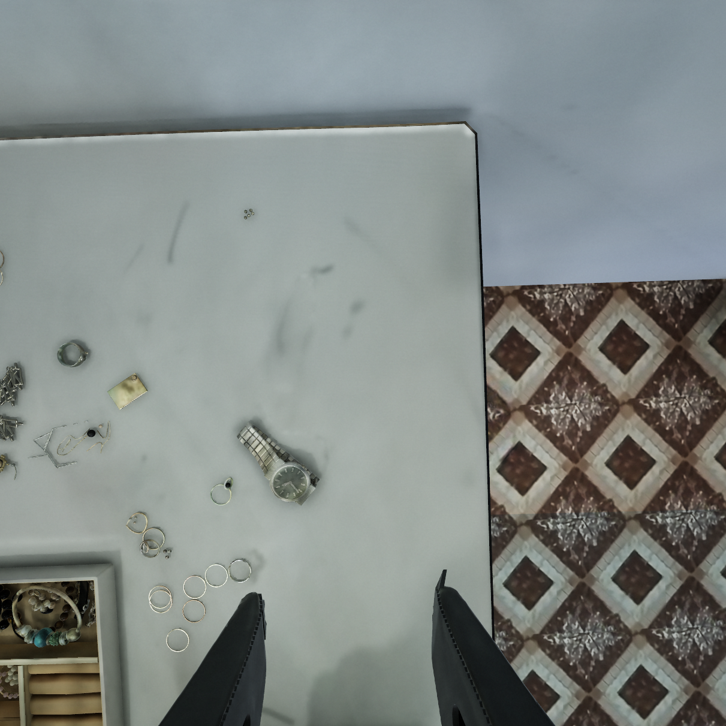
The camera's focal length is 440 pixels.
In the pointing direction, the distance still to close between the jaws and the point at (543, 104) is 37 cm.
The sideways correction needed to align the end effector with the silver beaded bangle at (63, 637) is 23 cm to the left.
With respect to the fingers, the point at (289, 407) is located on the left.
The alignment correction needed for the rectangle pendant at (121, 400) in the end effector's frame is 19 cm to the left and 9 cm down.
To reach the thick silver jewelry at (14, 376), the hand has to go left.
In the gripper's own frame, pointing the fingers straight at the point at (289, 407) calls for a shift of 5 cm to the left and 10 cm down.
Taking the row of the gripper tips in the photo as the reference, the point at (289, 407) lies above it.
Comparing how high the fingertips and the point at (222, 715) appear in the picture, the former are higher.
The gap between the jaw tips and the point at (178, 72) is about 37 cm.
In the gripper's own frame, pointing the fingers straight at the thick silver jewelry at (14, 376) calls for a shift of 28 cm to the left and 7 cm down.
